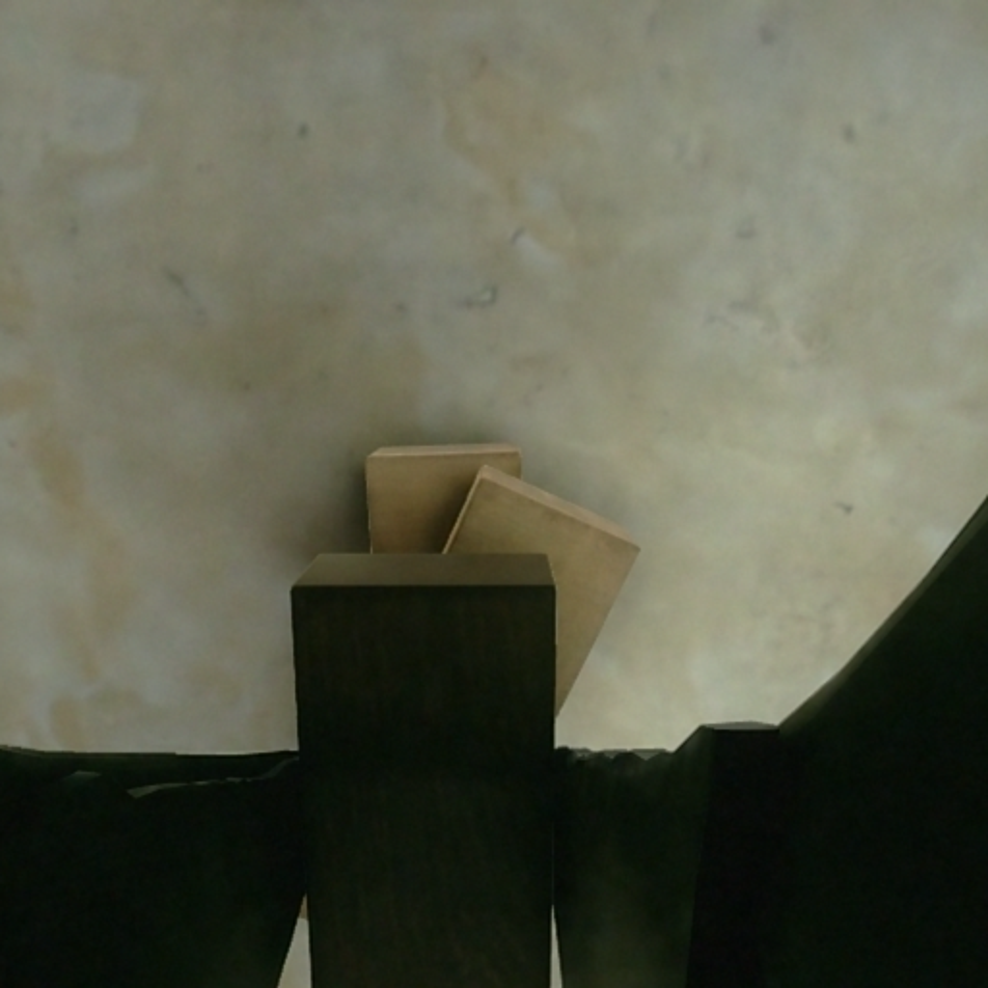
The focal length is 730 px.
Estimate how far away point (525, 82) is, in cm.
12.3
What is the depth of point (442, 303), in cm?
12.9
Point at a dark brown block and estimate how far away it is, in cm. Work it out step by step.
Position in the image: (408, 855)
Edge pixels: (299, 770), (555, 770)
Size in the image = 555 - 299 = 256 px
Physical size ≈ 3.0 cm
Distance = focal length · physical size / size in the image = 730 · 3.0 / 256 = 8.6 cm
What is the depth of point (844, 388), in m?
0.131
